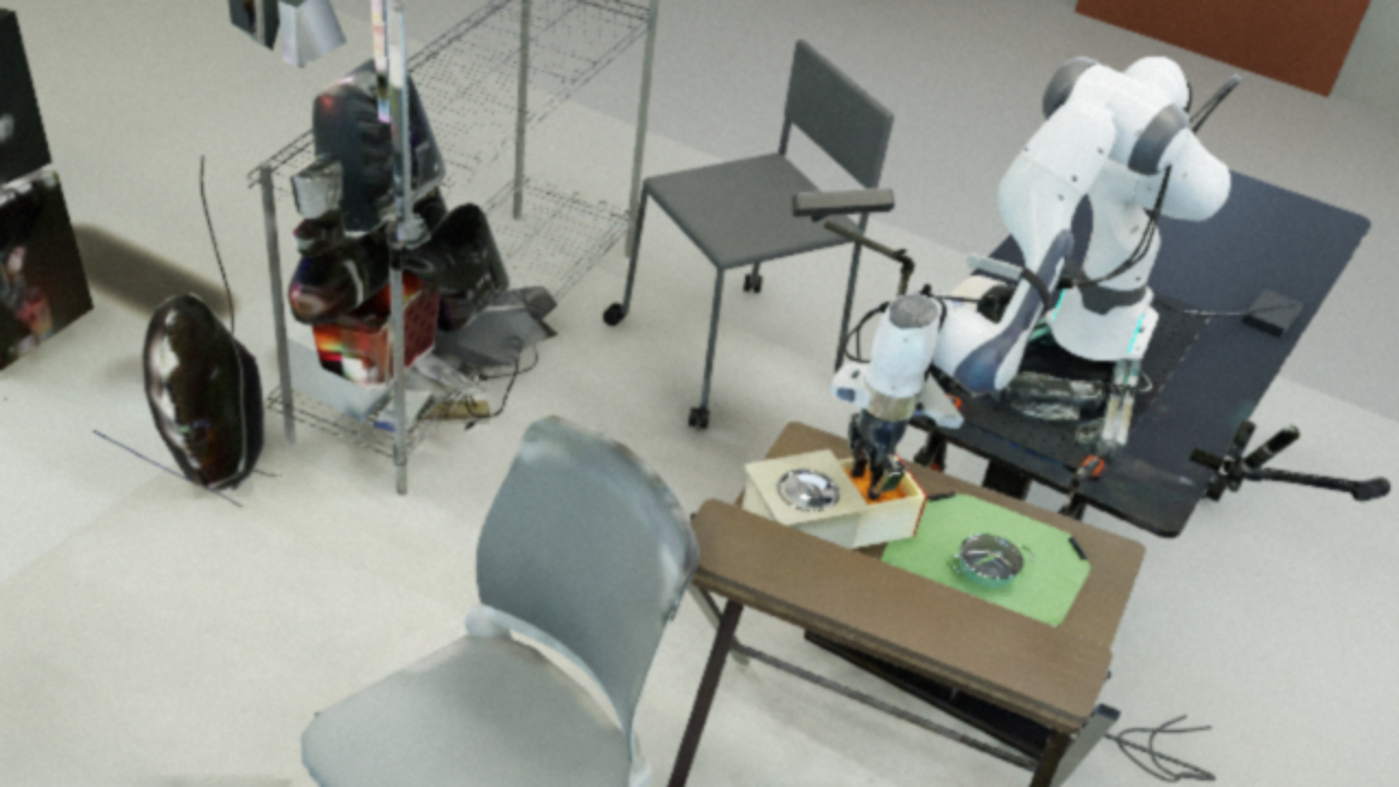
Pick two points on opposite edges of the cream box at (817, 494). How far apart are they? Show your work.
Physical span ≈ 29.1 cm
Edge pixels: (747, 476), (920, 520)
Span in pixels = √((920 − 747)² + (520 − 476)²) = 179 px
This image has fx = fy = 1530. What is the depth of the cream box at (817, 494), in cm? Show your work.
Distance from the camera = focal length × physical span ÷ span in pixels = 1530 × 29.1 ÷ 179 = 248.7 cm
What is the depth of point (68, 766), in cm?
293.3
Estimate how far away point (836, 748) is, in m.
3.081
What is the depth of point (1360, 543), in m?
3.629
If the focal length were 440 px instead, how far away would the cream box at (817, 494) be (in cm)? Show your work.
Distance from the camera = focal length × physical span ÷ span in pixels = 440 × 29.1 ÷ 179 = 71.5 cm
